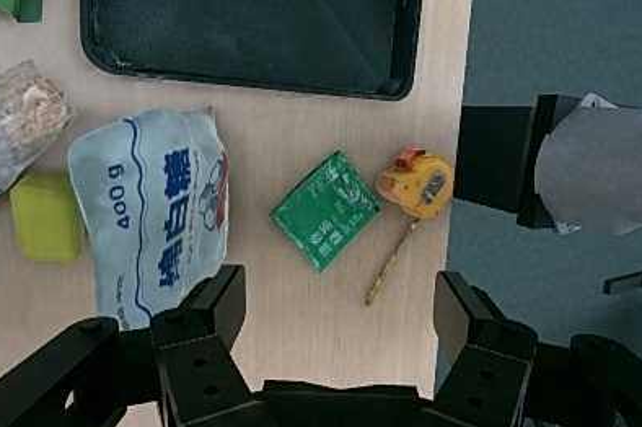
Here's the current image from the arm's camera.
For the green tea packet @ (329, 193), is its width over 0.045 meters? Yes.
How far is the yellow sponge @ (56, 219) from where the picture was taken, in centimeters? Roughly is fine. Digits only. 27
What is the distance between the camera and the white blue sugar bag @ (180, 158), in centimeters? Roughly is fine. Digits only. 25
